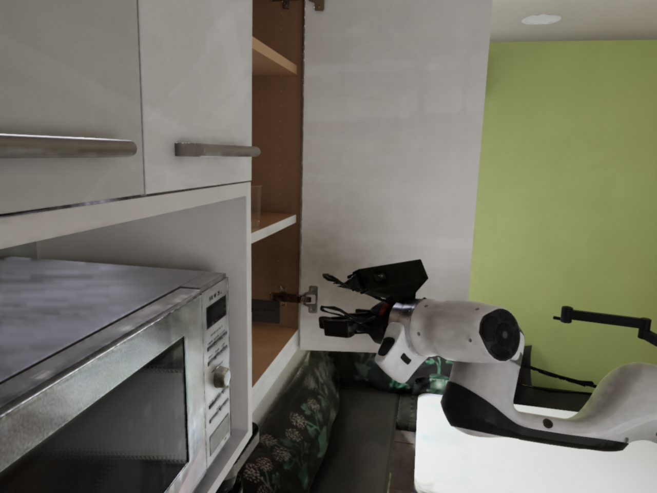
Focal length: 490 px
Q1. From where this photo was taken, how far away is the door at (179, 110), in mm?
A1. Depth: 514 millimetres.

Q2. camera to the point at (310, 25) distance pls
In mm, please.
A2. Somewhere near 1033 millimetres.

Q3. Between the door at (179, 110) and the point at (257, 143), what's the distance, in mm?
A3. My estimate is 603 millimetres.

